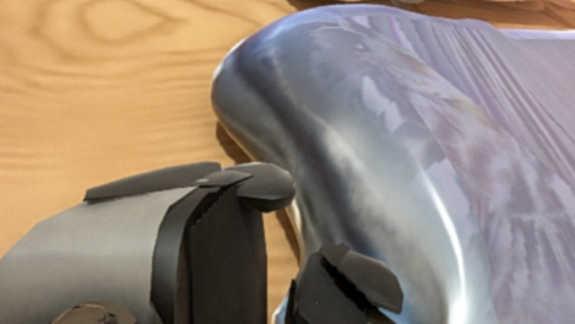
fingers to the point at <492, 301> forward along the tool axis	0.01m.
wrist-cam end effector alignment to the point at <492, 301>	Right 0.04m, down 0.01m.
